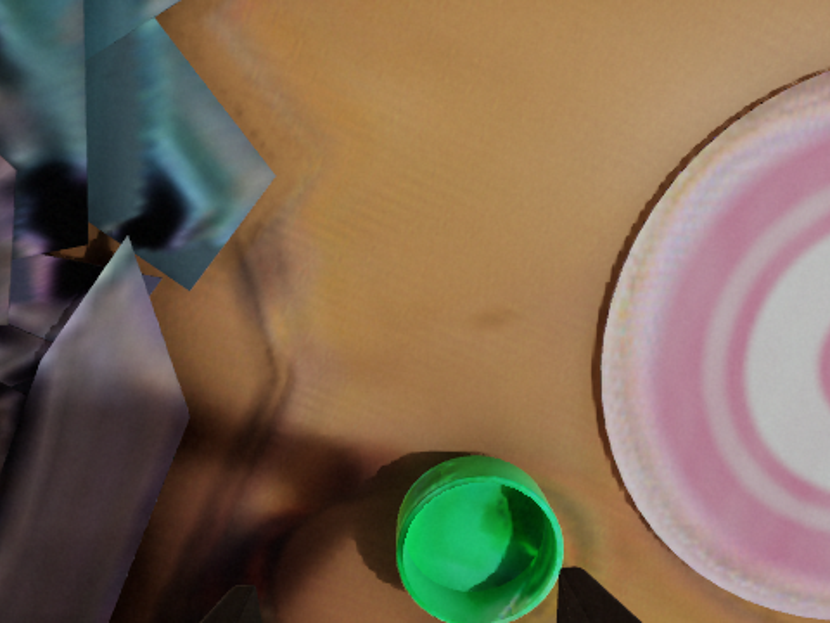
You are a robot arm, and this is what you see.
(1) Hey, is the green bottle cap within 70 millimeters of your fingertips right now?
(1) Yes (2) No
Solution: 1
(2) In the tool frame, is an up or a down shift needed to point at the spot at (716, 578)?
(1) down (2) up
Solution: 1
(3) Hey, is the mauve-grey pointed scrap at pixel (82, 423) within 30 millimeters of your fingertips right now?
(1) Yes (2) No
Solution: 2
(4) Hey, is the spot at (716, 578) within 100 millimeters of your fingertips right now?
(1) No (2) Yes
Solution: 2
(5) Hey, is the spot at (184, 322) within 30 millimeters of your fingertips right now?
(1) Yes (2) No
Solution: 2
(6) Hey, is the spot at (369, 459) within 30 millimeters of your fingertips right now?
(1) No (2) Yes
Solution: 1
